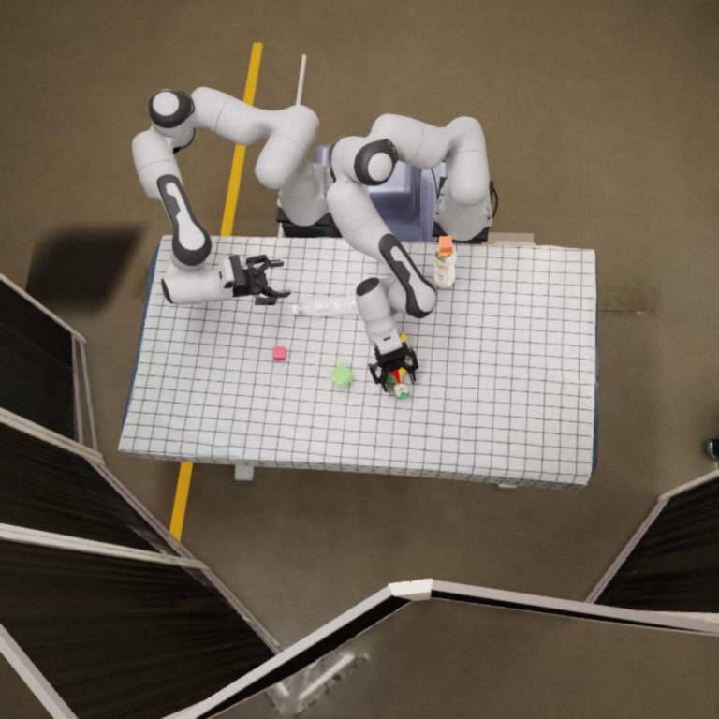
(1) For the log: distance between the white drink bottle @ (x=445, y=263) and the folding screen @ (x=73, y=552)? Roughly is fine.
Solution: Around 4 ft.
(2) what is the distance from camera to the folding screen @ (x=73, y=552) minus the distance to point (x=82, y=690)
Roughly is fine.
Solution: Around 2 ft.
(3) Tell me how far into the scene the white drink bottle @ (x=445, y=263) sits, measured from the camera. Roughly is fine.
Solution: Around 7 ft.
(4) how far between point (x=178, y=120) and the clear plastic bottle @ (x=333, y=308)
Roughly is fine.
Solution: Around 2 ft.
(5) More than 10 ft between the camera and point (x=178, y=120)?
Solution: No.
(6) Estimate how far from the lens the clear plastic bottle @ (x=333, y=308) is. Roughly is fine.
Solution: Around 8 ft.
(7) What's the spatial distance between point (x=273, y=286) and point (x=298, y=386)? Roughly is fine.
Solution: Around 1 ft.
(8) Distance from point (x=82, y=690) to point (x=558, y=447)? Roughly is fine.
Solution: Around 5 ft.
